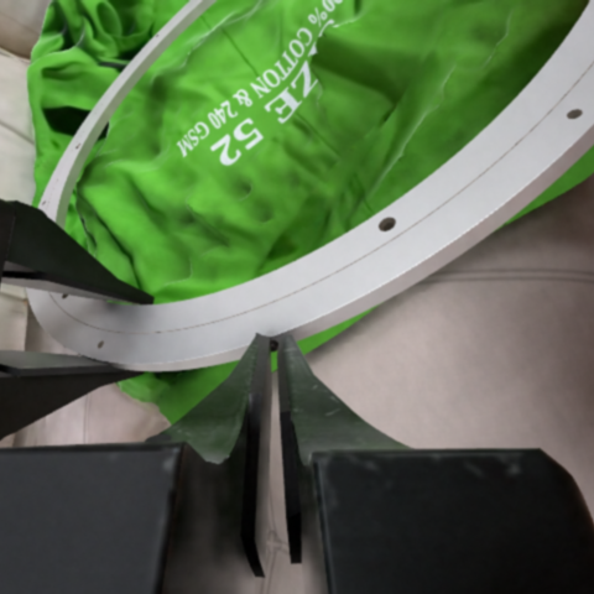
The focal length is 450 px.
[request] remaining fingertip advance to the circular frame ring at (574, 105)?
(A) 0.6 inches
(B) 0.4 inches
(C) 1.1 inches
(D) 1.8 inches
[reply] (D) 1.8 inches
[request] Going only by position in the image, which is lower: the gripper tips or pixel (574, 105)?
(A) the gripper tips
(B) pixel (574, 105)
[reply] (A) the gripper tips
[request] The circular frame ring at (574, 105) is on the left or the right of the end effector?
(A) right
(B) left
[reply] (A) right
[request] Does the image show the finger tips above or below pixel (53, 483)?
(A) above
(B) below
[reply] (A) above
